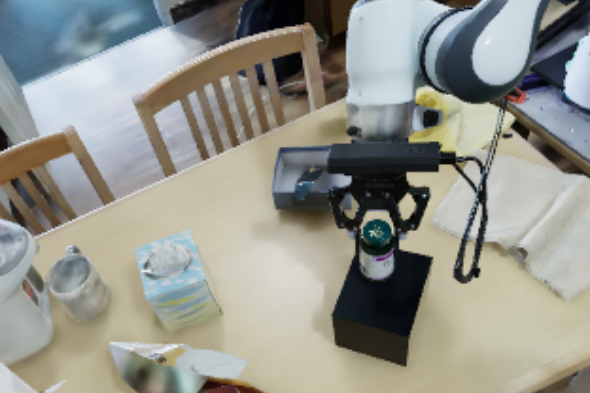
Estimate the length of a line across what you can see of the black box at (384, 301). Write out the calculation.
Real size ≈ 12.6 cm
Edge pixels: (340, 289), (421, 312)
Size in pixels = √((421 − 340)² + (312 − 289)²) = 84 px
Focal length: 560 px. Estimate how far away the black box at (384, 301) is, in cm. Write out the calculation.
Depth = focal length × real size / size in pixels = 560 × 12.6 / 84 = 84.0 cm
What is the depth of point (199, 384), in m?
0.85
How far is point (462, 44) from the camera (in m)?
0.61
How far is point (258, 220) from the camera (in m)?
1.16
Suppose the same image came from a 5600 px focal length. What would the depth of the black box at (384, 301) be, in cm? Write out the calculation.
Depth = focal length × real size / size in pixels = 5600 × 12.6 / 84 = 840.0 cm
